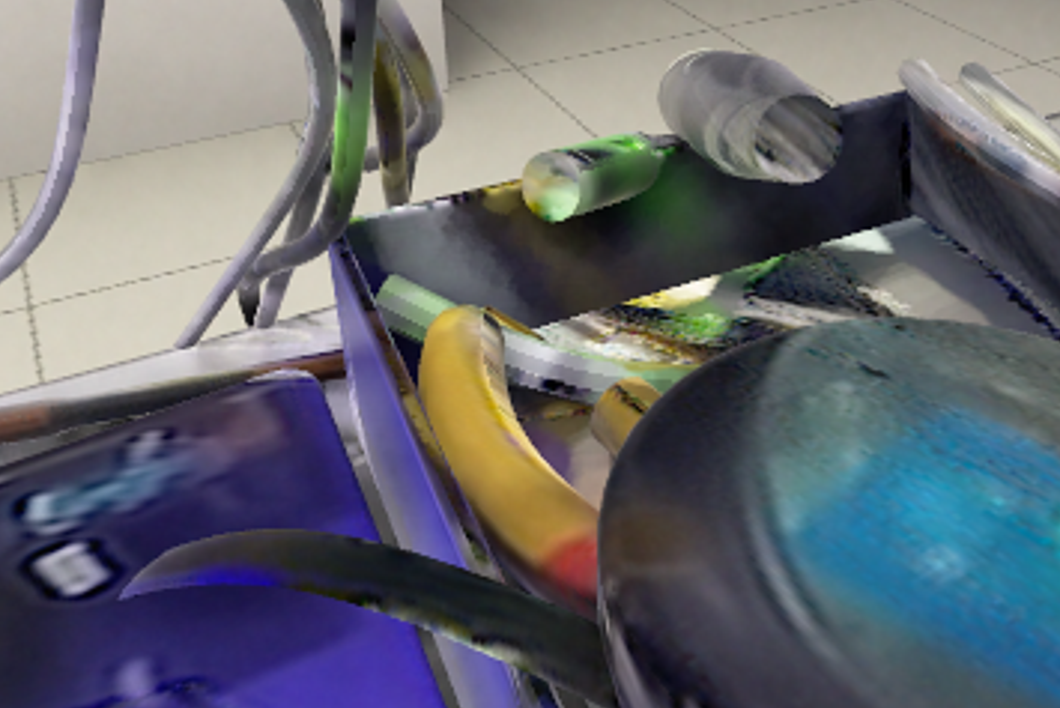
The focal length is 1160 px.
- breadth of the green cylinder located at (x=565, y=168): 1.1 centimetres.
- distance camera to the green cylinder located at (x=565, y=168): 18.0 centimetres.
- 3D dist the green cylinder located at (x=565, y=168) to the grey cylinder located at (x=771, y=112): 4.0 centimetres.
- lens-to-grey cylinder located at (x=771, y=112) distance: 15.2 centimetres.
